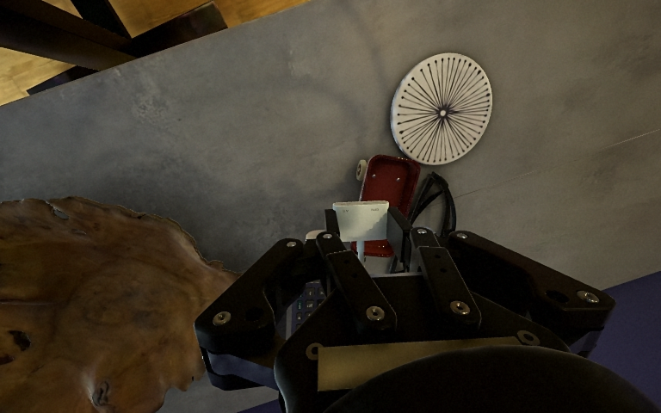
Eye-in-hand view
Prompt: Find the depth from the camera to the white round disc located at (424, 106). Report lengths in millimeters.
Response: 237

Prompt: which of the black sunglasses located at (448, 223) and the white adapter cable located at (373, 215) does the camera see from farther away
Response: black sunglasses

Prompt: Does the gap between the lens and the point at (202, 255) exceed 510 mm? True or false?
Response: false

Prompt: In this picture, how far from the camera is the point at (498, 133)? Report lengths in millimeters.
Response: 263

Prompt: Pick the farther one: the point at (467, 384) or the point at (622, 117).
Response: point at (622, 117)

